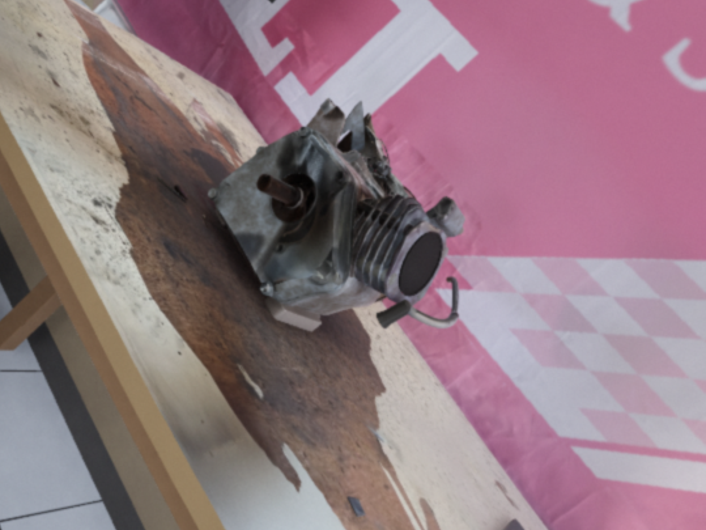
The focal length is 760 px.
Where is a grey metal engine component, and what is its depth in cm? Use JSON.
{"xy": [305, 246], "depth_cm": 80.2}
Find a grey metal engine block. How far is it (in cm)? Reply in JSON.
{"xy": [379, 270], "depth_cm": 76.8}
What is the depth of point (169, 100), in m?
1.105
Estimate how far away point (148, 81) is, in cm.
108.6
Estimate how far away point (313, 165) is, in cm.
82.6
